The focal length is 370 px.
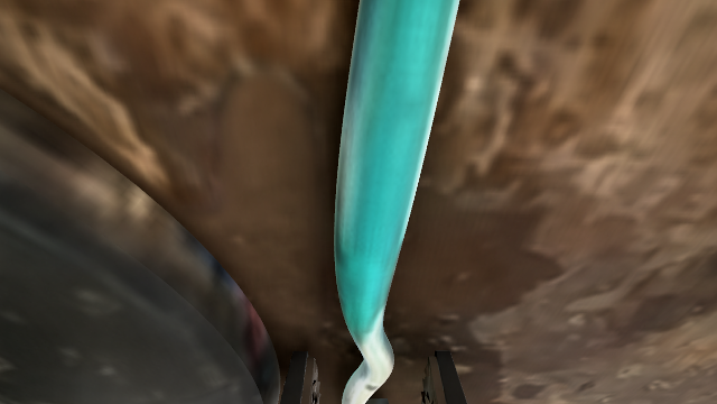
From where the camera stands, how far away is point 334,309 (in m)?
0.096

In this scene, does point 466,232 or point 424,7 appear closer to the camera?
point 424,7

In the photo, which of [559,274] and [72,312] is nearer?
[72,312]

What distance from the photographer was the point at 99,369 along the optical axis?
7.8 centimetres

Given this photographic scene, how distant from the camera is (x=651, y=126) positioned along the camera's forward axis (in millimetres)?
64

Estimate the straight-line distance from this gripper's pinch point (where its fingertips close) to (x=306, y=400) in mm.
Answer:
24

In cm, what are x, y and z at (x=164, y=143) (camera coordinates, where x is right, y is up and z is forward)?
(-3.4, 1.0, 6.5)

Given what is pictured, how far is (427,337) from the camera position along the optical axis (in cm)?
10.5

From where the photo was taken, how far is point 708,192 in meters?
0.073

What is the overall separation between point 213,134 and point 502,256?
6.6cm

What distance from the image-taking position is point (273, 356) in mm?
105

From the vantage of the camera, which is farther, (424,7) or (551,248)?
(551,248)

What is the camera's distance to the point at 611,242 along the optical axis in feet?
0.268

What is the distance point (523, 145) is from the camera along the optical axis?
6.6cm

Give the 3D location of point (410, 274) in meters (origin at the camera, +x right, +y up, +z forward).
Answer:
(0.012, -0.017, 0.088)

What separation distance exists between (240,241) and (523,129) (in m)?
0.060

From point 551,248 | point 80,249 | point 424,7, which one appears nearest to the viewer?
point 424,7

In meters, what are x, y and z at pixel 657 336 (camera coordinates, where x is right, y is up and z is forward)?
(0.086, -0.038, 0.106)

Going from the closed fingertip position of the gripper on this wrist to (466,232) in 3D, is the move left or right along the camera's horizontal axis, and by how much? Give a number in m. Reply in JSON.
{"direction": "right", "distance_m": 0.019}

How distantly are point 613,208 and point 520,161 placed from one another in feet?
0.082

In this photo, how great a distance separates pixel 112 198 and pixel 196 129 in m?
0.019

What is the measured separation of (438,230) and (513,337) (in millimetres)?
50

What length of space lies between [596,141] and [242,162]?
0.063 meters

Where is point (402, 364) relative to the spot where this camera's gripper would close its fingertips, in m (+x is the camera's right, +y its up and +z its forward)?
(0.010, 0.002, 0.007)

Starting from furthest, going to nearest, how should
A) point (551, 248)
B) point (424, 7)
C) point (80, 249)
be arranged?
point (551, 248), point (80, 249), point (424, 7)

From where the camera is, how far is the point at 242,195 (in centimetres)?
7.2
